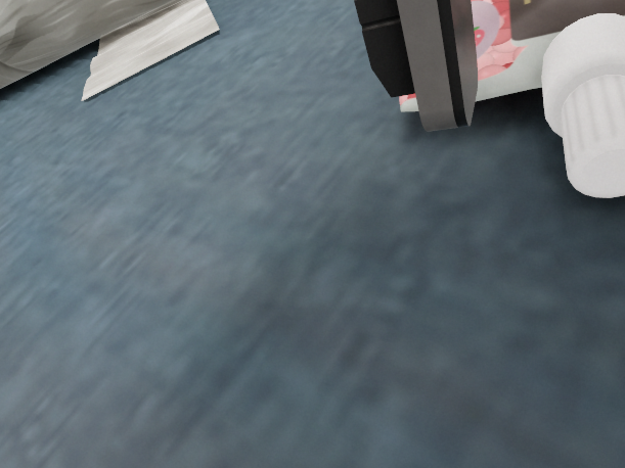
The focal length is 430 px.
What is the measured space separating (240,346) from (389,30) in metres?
0.06

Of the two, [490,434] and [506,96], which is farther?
[506,96]

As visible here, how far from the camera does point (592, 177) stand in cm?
6.5

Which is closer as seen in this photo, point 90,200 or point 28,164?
point 90,200

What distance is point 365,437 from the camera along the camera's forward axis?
0.06 m

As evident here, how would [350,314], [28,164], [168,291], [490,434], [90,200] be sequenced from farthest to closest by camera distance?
[28,164]
[90,200]
[168,291]
[350,314]
[490,434]

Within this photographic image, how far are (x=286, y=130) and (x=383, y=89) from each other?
0.03 m

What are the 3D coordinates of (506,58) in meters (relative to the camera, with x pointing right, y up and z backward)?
(0.042, 0.037, -0.088)

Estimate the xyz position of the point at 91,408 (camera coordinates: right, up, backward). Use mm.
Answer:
(-41, -33, -84)

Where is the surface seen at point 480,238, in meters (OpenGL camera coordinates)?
(0.031, -0.001, -0.075)

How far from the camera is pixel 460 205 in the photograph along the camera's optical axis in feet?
0.27

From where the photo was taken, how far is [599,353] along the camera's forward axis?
0.06 m

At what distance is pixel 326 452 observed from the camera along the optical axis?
0.201 feet

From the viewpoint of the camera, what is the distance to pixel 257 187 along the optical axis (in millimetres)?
112

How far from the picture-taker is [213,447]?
2.72 inches

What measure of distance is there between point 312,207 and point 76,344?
0.06 meters

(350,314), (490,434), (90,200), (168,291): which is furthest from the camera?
(90,200)

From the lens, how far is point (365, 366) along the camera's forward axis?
0.07 meters

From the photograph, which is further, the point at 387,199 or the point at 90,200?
the point at 90,200

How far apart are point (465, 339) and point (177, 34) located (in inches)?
8.05

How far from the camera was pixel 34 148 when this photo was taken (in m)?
0.18

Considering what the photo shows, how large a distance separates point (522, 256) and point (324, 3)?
151 mm

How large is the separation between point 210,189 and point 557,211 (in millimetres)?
85
